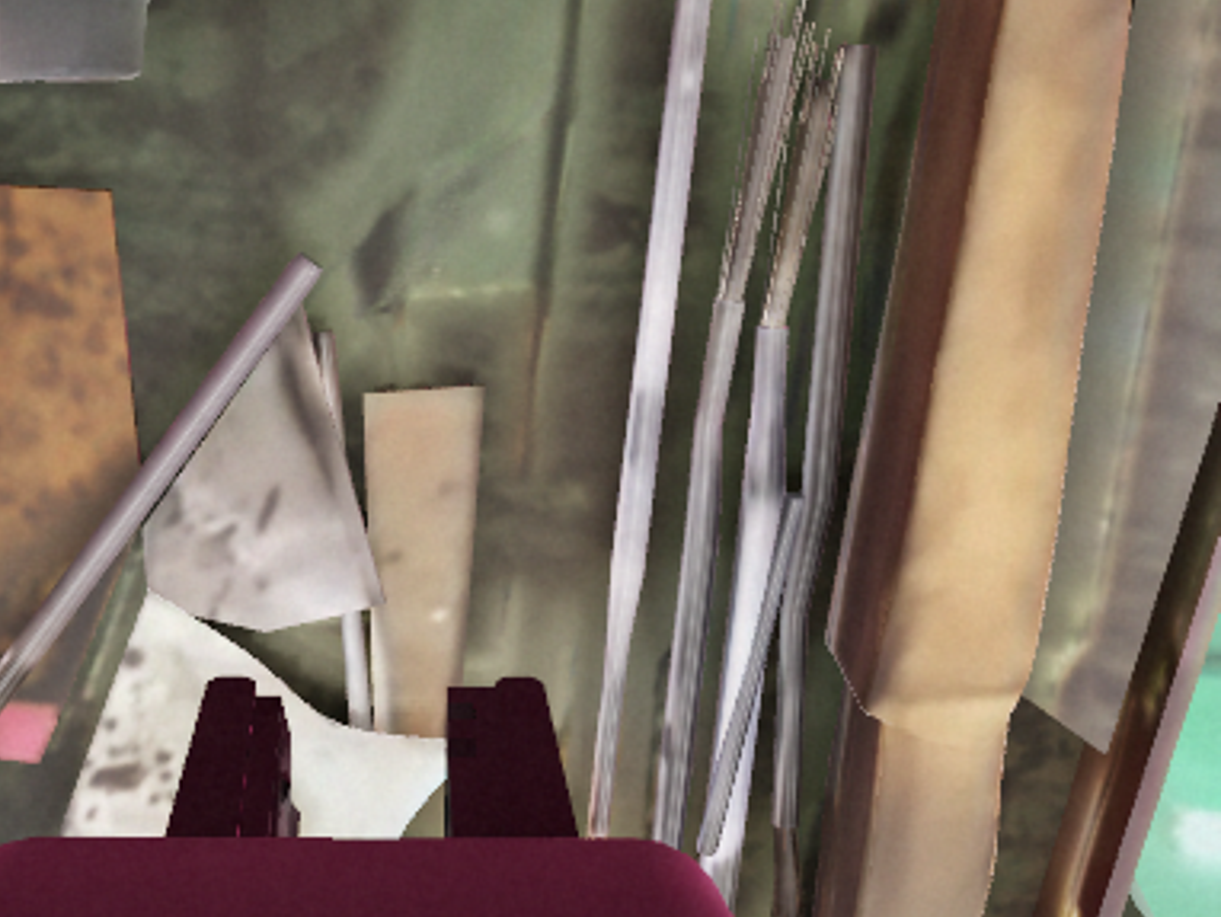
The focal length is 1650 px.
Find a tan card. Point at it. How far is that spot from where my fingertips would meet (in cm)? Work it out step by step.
Where the fingertips would meet: pixel (376, 765), depth ~ 12.8 cm
Tan card: pixel (423, 666), depth ~ 26.0 cm
Ahead = object depth - fingertip depth = 26.0 - 12.8 = 13.2 cm
Right of the fingertips ~ 0.5 cm
Down from the fingertips ~ 0.4 cm
Distance = sqrt(ahead**2 + right**2 + down**2) = sqrt(13.2**2 + 0.5**2 + 0.4**2) = 13.2 cm
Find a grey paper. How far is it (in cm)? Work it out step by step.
Pixel: (282, 503)
Edges: (157, 506), (344, 454)
Size in the image = sqrt((344 - 157)**2 + (506 - 454)**2) = 194 px
True size ~ 3.0 cm
Depth = focal length * true size / size in the image = 1650 * 3.0 / 194 = 25.5 cm
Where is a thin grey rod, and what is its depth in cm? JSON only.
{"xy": [650, 343], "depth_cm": 24.2}
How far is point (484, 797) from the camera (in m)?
0.112
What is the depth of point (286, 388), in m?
0.245
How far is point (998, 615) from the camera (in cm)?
22.9
